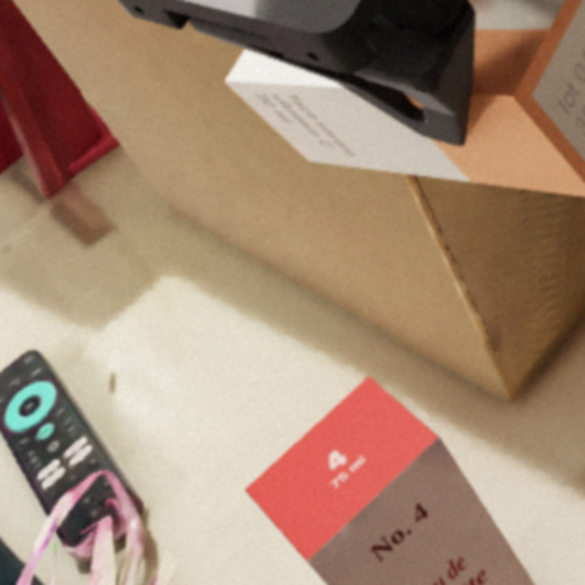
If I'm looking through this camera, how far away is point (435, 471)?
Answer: ~401 millimetres
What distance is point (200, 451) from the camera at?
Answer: ~635 millimetres
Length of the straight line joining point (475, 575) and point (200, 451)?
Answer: ~227 millimetres
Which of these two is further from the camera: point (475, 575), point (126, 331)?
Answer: Point (126, 331)
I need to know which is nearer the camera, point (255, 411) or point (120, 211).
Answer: Point (255, 411)
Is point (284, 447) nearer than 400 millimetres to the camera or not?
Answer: No
